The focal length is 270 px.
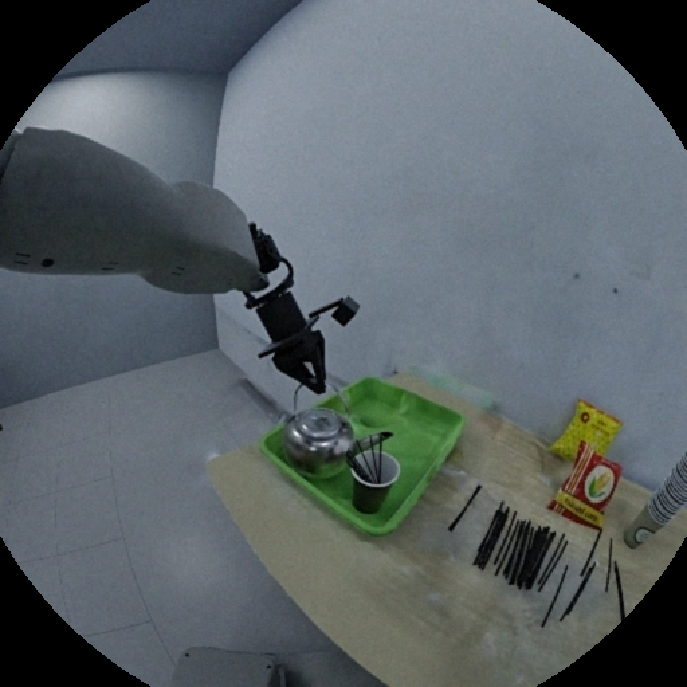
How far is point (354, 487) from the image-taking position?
1.152ft

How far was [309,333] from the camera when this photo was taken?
37.0 centimetres

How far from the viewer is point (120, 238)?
133mm

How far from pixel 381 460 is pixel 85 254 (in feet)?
1.403

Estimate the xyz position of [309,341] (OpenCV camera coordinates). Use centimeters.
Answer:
(-4.5, -0.3, 35.7)

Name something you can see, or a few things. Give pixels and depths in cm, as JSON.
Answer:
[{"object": "steel kettle", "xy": [318, 454], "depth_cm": 38.6}, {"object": "red snack bag", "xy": [601, 474], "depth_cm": 28.6}]

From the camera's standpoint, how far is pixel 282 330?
0.352m

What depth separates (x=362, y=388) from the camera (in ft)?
2.131

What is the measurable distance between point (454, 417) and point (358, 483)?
0.299m

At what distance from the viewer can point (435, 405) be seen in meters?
0.566

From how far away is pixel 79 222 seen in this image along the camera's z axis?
0.098 m

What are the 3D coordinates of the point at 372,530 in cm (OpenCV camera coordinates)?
(3.7, 24.1, 29.1)

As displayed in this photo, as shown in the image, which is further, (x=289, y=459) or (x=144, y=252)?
(x=289, y=459)

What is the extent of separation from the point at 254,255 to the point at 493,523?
0.525 m

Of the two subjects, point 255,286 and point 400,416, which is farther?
point 400,416

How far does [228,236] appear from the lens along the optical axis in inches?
9.19

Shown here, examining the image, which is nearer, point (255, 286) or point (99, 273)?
point (99, 273)

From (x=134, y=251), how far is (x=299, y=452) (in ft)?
1.135
